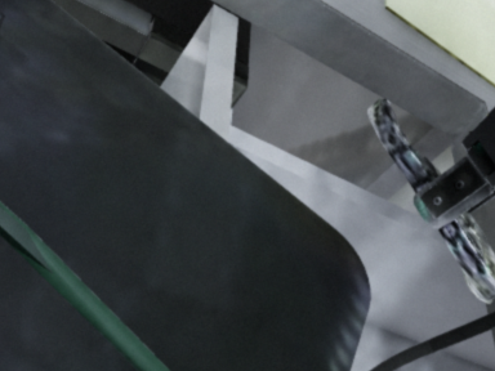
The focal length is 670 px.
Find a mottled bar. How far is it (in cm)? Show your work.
Pixel: (473, 250)
Edges: (461, 268), (491, 250)
Span in pixels = √((491 - 461)² + (268 - 250)²) = 35 px
True span ≈ 1.7 cm
Distance = focal length · true span / span in pixels = 670 · 1.7 / 35 = 32.5 cm
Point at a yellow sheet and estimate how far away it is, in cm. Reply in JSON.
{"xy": [451, 5], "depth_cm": 55.4}
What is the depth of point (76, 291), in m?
0.131
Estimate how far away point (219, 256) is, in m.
0.229
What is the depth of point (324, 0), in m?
0.428
